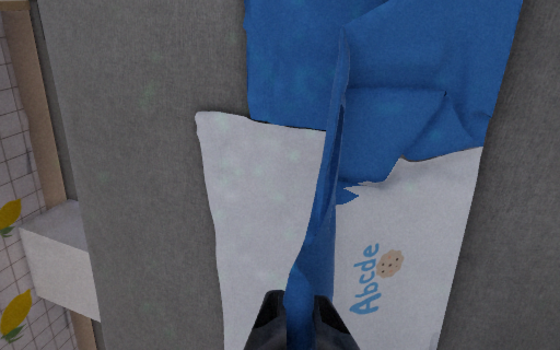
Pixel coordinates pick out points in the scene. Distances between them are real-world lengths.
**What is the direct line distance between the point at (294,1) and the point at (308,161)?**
0.109 m

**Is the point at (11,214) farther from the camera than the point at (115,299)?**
Yes

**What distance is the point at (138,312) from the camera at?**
0.476 m

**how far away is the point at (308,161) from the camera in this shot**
0.292 m

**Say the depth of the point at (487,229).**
0.285 m

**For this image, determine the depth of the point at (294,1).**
0.253 m

